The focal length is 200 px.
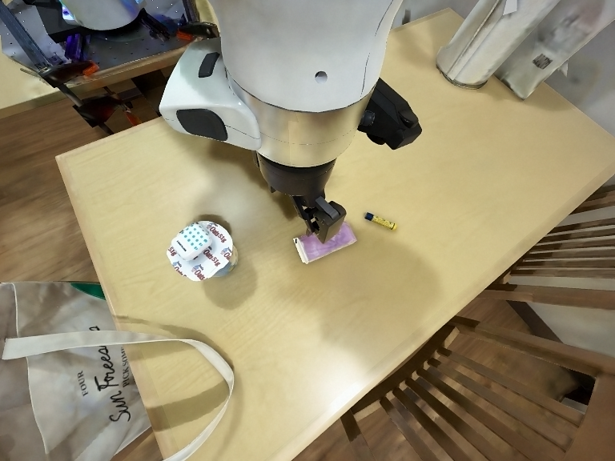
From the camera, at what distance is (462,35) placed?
0.55 m

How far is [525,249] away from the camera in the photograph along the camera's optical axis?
460mm

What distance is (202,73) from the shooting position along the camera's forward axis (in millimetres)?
122

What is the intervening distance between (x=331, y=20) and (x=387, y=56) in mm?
780

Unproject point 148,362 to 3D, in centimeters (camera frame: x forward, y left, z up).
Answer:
(34.6, 27.1, -22.6)

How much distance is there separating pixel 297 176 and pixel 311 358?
13.38 inches

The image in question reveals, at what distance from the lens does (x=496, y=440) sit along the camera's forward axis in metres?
0.98

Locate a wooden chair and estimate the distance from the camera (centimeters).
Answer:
(596,435), 30.3 centimeters

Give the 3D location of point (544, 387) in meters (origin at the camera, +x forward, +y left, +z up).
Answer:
(1.067, -1.251, -0.829)

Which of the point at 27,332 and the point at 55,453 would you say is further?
the point at 27,332

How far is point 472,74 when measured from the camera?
0.58 m

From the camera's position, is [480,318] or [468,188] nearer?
[468,188]

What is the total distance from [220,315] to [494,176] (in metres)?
0.72

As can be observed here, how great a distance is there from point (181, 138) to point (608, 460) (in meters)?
0.93

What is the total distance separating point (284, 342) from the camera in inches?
14.53

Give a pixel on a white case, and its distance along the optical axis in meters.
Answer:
(196, 242), 0.311 meters

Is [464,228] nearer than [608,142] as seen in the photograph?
Yes

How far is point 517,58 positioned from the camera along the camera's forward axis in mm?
578

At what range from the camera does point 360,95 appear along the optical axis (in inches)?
4.07
